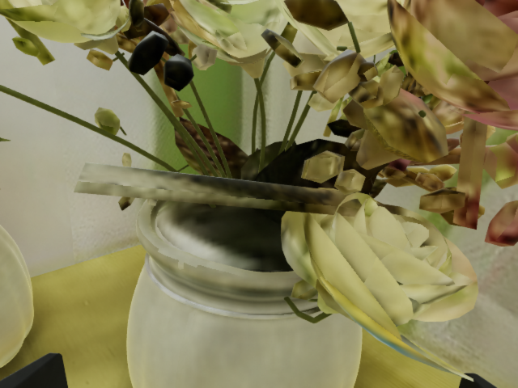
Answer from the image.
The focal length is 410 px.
How big is the gap between the gripper tips and the point at <299, 331>? [mm]
26 mm
What depth would a depth sensor at the camera report for the point at <132, 329>?
[1] 77 mm
[2] 143 mm
2
What do the fingertips have to move, sideways, up/down and forward/back, to reach the point at <287, 303>? [mm]
7 mm right, 10 mm up and 19 mm forward
How far does the point at <132, 329> sit to either side of the jaws?
[1] 46 mm right
[2] 46 mm left
2
